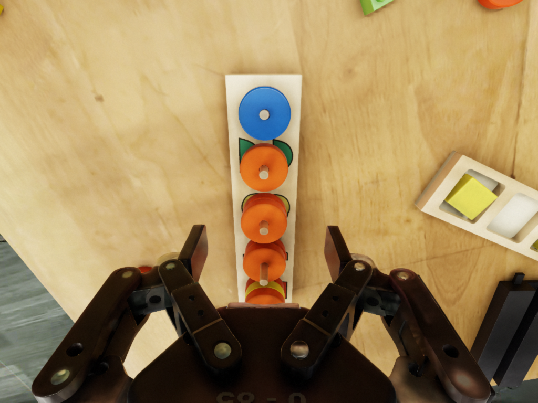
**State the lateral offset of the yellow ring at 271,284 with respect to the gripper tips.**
0.5 centimetres to the right

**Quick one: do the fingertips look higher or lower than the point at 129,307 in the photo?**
Higher

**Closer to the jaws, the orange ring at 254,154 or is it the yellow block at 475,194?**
The orange ring

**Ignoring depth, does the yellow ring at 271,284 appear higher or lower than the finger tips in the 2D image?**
Lower

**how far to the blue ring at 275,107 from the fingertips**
About 8.3 centimetres

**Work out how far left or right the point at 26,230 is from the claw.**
22.1 centimetres to the left

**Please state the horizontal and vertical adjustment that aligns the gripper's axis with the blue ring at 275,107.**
0.7 centimetres to the right / 7.1 centimetres up

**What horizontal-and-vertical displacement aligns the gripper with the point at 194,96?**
5.3 centimetres to the left / 7.5 centimetres up

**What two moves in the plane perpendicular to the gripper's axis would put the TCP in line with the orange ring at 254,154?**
0.9 centimetres to the left / 3.7 centimetres up

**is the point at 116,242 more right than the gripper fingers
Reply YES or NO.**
NO

